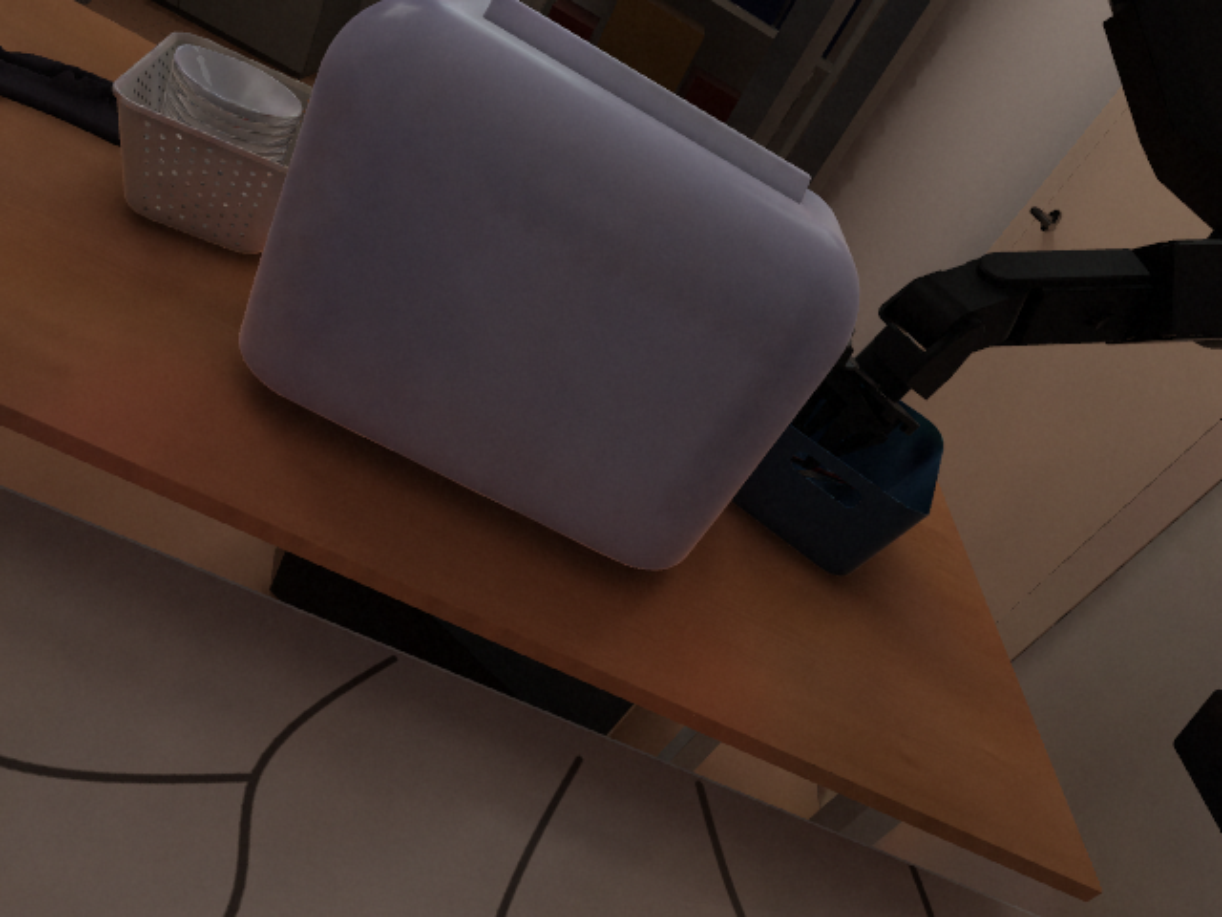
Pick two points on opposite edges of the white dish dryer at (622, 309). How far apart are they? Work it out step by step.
Real size ≈ 34.3 cm
Edge pixels: (296, 146), (805, 401)
Apparent size = sqrt((805 - 296)^2 + (401 - 146)^2) = 569 px
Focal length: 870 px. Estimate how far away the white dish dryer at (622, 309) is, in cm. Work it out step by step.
Distance from the camera = focal length * real size / apparent size = 870 * 34.3 / 569 = 52.4 cm
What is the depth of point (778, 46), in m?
1.033
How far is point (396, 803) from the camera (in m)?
0.534
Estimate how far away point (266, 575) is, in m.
1.449
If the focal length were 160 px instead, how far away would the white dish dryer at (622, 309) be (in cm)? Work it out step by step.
Distance from the camera = focal length * real size / apparent size = 160 * 34.3 / 569 = 9.6 cm
